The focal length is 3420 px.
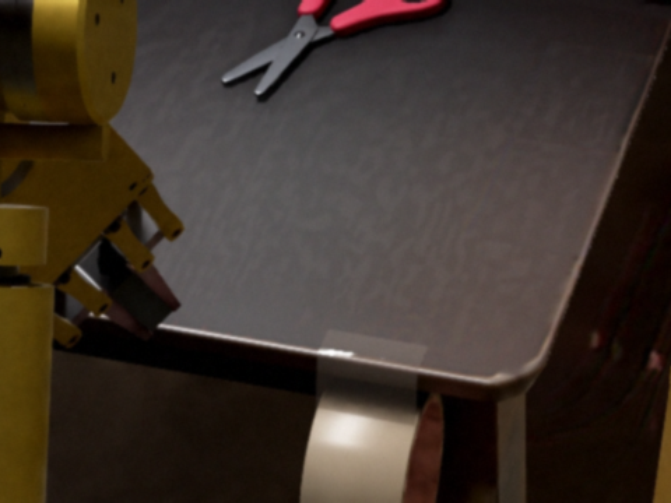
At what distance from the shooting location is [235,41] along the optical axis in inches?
67.79

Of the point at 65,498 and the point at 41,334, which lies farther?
the point at 65,498

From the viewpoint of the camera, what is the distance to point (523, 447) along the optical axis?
1694 mm

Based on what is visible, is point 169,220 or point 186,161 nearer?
point 169,220

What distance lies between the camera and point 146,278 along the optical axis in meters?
1.468

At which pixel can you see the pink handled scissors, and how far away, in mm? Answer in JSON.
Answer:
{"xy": [281, 60], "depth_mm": 1699}

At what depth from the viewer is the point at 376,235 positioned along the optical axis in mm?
1600

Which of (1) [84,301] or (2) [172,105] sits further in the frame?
(2) [172,105]

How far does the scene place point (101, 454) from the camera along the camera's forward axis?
260.8 centimetres

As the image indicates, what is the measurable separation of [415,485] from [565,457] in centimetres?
98.4

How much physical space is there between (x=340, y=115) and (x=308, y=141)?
26mm

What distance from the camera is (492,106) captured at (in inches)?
65.82

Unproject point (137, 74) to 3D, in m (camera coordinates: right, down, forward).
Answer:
(-0.099, -0.088, 1.704)

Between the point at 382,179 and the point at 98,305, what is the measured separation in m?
0.237

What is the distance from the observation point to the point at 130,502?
2.566 metres

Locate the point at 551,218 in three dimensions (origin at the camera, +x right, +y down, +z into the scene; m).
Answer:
(0.101, -0.015, 1.604)

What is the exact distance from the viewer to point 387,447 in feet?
5.033

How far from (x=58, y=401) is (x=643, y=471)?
45.8 cm
